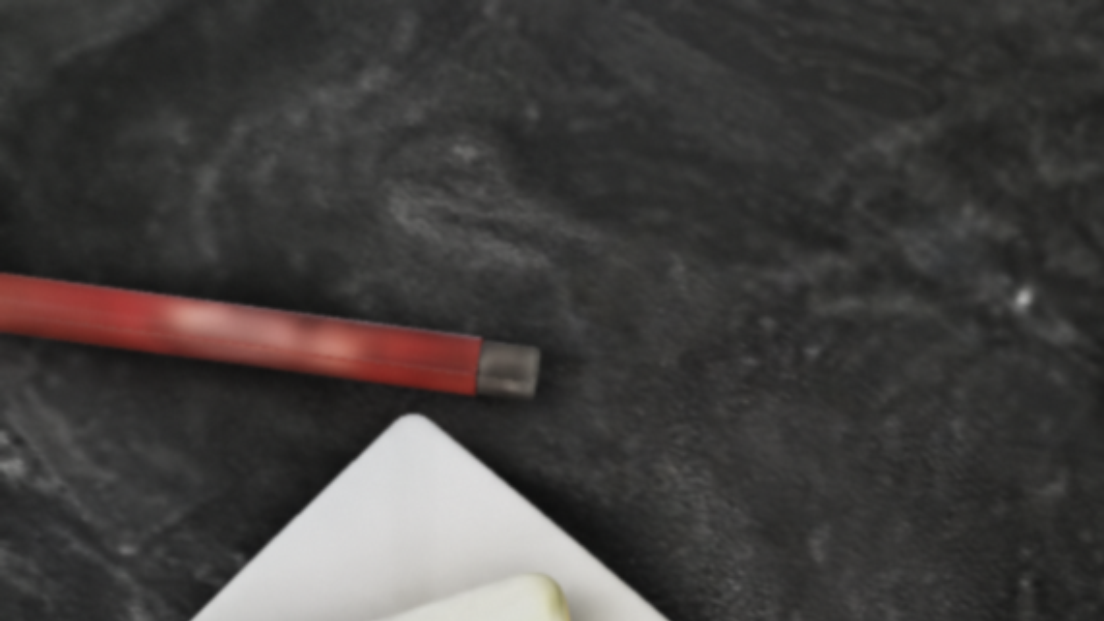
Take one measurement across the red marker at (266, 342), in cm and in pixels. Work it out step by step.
Real size ≈ 1.2 cm
Endpoints: (263, 367), (271, 309)
Size in pixels = √((271 − 263)² + (367 − 309)²) = 59 px
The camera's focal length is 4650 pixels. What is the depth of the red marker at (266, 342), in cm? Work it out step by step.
Depth = focal length × real size / size in pixels = 4650 × 1.2 / 59 = 94.6 cm
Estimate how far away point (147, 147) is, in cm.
103.2
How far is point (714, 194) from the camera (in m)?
1.028
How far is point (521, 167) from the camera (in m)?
1.031
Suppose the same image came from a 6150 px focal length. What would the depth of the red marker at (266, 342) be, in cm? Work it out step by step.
Depth = focal length × real size / size in pixels = 6150 × 1.2 / 59 = 125.1 cm
